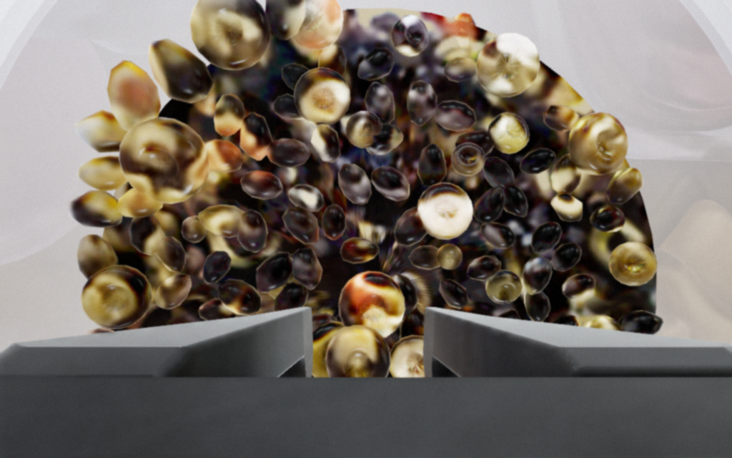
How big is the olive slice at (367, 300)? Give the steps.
Actual size: about 1.7 cm
Edge pixels: (341, 293), (404, 311)
Apparent size = sqrt((404 - 341)^2 + (311 - 293)^2) = 66 px
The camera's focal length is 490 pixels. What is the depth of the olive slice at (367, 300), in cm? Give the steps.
Distance = focal length * actual size / apparent size = 490 * 1.7 / 66 = 12.6 cm
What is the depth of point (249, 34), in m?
0.133
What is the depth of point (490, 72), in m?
0.139
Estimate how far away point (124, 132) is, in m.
0.130
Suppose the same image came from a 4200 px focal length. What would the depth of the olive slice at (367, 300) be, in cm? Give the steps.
Distance = focal length * actual size / apparent size = 4200 * 1.7 / 66 = 108.2 cm
